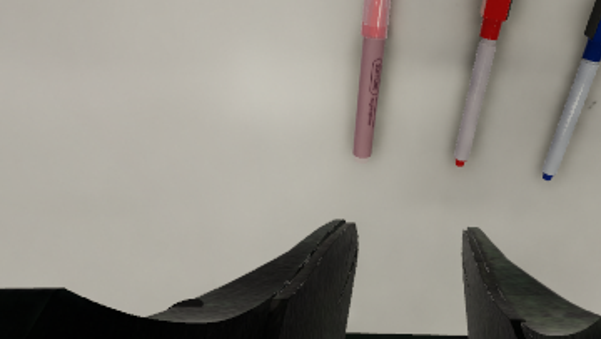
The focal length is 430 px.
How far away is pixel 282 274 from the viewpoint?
99 mm

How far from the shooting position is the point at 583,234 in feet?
0.81

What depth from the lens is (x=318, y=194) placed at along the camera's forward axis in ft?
0.94

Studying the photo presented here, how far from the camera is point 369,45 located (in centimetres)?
21.9

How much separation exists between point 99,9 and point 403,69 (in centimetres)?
16.3

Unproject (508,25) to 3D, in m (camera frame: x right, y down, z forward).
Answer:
(0.110, -0.076, 0.205)

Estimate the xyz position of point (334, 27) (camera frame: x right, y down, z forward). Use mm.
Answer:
(22, -76, 233)

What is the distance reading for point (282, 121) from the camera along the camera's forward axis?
268 millimetres

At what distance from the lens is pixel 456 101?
232 mm

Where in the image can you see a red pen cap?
(489,12)

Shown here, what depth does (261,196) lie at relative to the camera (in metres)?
0.30

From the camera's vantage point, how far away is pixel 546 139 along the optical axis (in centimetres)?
22.6
